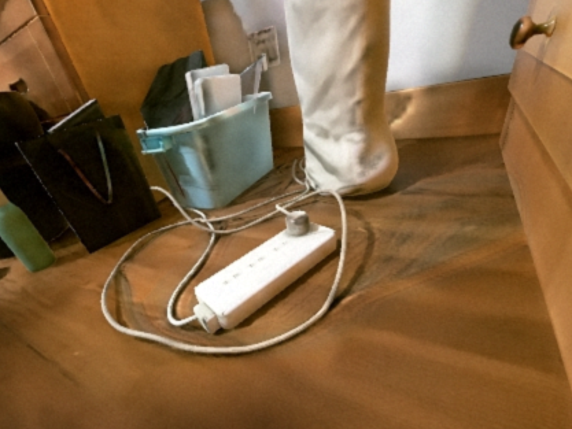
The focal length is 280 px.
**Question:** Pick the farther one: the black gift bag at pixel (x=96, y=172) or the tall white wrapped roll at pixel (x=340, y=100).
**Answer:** black gift bag

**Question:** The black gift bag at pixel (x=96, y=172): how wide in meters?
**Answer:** 0.166

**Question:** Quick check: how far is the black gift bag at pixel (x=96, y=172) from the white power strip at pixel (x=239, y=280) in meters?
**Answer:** 0.366

